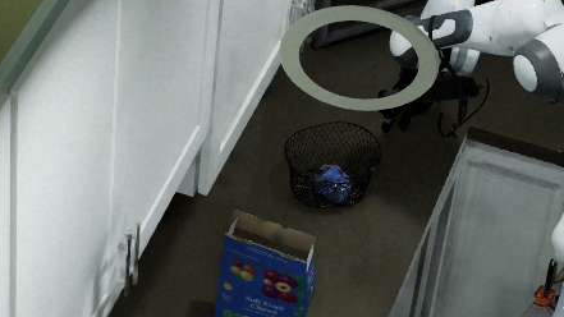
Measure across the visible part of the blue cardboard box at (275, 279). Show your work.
Real span: about 18.3 cm
Edge pixels: (221, 266), (315, 289)
Apparent span = sqrt((315 - 221)^2 + (289 - 266)^2) = 97 px
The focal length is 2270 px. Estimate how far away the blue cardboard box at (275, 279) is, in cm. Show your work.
Depth = focal length * real span / apparent span = 2270 * 18.3 / 97 = 428.3 cm
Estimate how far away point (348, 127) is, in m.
4.819
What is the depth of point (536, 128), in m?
4.843
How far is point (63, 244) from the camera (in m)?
3.219
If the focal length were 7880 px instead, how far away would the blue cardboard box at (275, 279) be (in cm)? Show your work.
Depth = focal length * real span / apparent span = 7880 * 18.3 / 97 = 1486.6 cm
